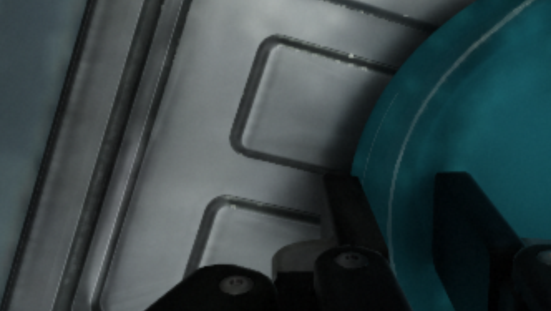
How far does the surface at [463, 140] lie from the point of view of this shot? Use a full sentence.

As far as I can tell, the surface at [463, 140] is 17.6 cm from the camera.

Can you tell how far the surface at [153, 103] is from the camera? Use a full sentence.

Measured from the camera, the surface at [153, 103] is 15.9 cm away.

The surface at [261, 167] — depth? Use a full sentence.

The depth of the surface at [261, 167] is 17.1 cm.

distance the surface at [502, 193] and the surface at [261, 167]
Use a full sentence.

The surface at [502, 193] and the surface at [261, 167] sit about 5.4 cm from each other.

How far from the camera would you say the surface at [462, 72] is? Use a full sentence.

The picture puts the surface at [462, 72] at a depth of 16.4 cm.

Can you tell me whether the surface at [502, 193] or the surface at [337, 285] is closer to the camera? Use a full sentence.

Between the surface at [337, 285] and the surface at [502, 193], the nearer to the camera turns out to be the surface at [337, 285].

